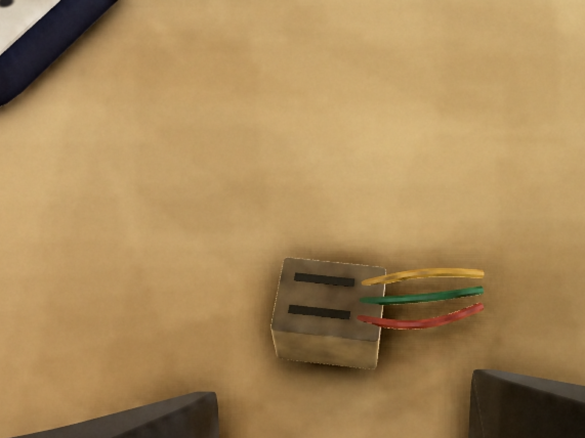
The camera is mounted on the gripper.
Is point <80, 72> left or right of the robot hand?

left

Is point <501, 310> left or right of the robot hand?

right

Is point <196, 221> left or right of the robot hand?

left

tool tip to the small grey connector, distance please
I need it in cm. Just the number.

1.7

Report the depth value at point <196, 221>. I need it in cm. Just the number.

11.7

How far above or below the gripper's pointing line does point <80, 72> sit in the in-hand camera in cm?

up by 4.1

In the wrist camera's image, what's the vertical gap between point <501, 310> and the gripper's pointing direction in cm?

up by 0.9

